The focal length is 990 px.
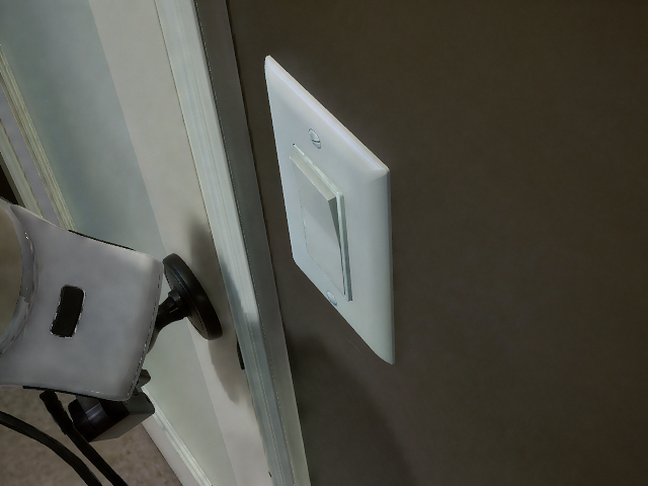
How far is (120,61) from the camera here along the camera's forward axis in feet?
1.80

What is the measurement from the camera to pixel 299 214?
410mm

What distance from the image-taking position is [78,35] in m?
0.67

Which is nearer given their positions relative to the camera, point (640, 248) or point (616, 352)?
point (640, 248)

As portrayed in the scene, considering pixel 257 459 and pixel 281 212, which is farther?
pixel 257 459

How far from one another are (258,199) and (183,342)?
1.624 ft

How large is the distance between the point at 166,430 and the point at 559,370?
3.825 ft

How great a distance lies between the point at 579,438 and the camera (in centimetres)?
30.6

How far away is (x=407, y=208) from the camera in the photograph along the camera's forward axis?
1.083ft

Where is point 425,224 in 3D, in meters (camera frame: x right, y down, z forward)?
(0.033, -0.006, 0.324)

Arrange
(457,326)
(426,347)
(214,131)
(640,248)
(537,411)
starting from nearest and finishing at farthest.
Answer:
(640,248)
(537,411)
(457,326)
(426,347)
(214,131)

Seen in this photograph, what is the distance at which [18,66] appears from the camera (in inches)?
37.23

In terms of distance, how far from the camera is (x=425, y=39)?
0.27 metres

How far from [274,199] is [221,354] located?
1.014 ft

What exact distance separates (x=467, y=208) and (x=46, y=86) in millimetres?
659

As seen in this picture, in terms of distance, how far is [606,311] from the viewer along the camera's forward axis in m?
0.26

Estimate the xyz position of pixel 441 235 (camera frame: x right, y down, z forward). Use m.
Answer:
(0.038, -0.002, 0.318)

